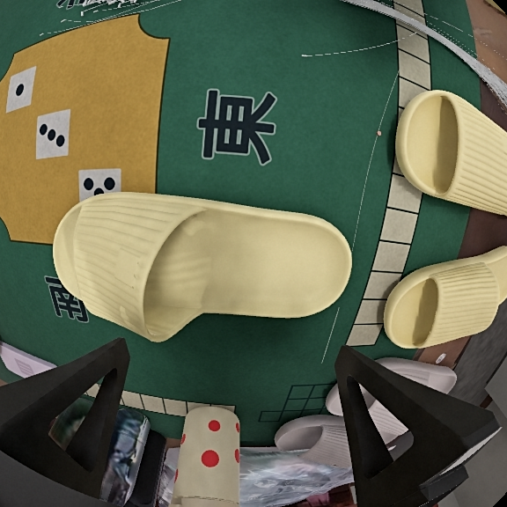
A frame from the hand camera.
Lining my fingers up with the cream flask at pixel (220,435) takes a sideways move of 0.7 inches to the left.
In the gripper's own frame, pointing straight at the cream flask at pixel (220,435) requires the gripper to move down.
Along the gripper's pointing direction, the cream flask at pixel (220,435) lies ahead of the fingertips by 2.4 inches.
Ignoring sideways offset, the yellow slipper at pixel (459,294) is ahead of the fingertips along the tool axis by 2.3 inches.
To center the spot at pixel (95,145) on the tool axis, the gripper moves 4.6 inches to the left and 4.0 inches up.
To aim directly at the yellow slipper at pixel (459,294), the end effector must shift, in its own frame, down.
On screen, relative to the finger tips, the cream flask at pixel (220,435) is lower.
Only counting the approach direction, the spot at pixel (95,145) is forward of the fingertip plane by 4.5 inches.
